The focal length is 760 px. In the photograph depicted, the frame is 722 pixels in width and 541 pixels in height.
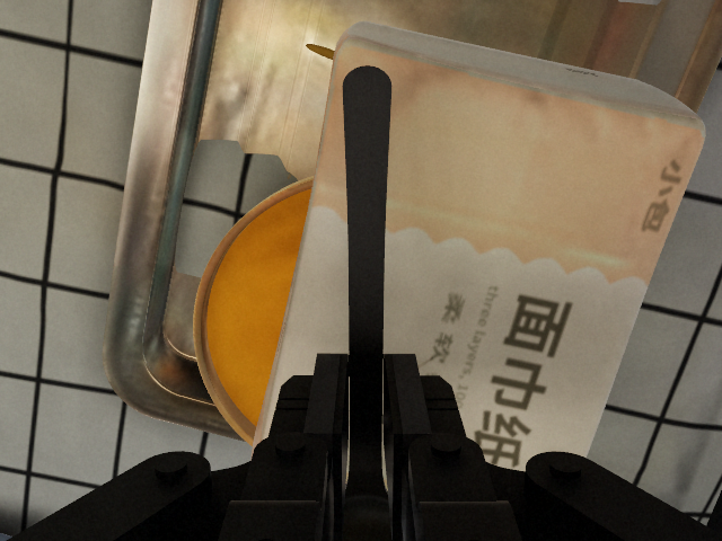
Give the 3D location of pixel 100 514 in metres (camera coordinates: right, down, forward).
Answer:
(-0.037, 0.035, 0.107)

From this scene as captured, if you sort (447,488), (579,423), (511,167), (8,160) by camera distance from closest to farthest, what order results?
(447,488)
(511,167)
(579,423)
(8,160)

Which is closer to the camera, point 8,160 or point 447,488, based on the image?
point 447,488

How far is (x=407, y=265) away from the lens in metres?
0.190

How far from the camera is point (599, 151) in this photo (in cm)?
17.9

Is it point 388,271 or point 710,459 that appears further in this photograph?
point 710,459

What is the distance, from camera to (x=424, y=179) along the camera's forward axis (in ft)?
0.598

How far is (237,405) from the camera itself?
0.882 ft

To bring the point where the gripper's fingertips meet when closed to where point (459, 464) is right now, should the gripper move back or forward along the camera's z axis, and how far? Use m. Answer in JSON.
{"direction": "back", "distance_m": 0.043}

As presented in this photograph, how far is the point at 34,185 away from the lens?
0.293m

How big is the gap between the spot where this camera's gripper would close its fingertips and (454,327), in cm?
4.3

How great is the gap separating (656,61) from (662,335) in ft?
0.365

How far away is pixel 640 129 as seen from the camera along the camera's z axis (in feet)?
0.581

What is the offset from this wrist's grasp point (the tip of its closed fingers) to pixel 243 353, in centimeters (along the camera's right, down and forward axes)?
(-4.2, -0.1, 10.0)

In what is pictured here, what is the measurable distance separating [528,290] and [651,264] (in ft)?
0.102

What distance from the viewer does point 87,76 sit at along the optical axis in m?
0.279

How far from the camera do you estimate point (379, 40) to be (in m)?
0.182

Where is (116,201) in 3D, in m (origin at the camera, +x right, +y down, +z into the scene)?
(-0.095, -0.027, 0.294)

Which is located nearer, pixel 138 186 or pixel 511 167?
pixel 511 167

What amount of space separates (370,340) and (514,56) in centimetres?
10.0

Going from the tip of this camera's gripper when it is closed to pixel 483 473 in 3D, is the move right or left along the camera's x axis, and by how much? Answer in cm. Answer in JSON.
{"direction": "right", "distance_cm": 1.8}

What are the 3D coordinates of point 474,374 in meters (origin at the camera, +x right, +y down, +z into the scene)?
(0.030, 0.028, 0.200)

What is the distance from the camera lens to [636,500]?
0.110m

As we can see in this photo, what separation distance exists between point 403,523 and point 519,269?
0.080 meters

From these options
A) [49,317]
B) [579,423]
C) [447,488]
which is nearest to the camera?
[447,488]

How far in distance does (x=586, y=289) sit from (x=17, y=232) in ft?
0.729

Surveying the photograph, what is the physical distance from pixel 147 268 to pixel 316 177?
12.7cm
